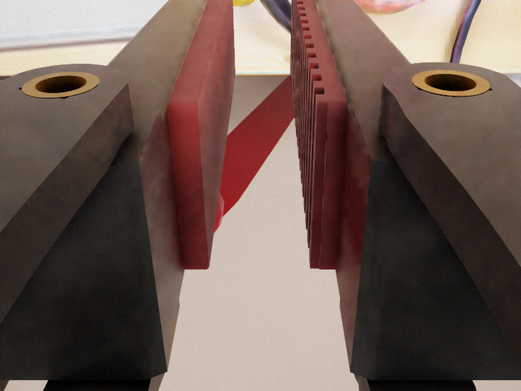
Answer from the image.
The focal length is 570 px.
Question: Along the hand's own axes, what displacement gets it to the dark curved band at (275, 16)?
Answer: right by 0.2 inches, then down by 1.2 inches, then forward by 5.3 inches

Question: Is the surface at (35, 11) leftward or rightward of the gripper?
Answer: left

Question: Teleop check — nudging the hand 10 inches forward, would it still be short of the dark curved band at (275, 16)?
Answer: no

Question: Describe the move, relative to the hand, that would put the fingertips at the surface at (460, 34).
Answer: right by 3.7 inches, then down by 1.7 inches, then forward by 6.0 inches

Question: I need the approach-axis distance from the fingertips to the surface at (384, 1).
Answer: 5.8 inches

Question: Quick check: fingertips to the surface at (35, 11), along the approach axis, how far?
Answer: 6.1 inches

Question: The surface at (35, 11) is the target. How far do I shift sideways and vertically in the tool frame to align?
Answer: left by 4.2 inches, then down by 1.3 inches

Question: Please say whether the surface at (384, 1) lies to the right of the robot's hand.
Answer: yes

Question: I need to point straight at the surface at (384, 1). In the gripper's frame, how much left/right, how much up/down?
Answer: right by 2.1 inches, then down by 1.0 inches

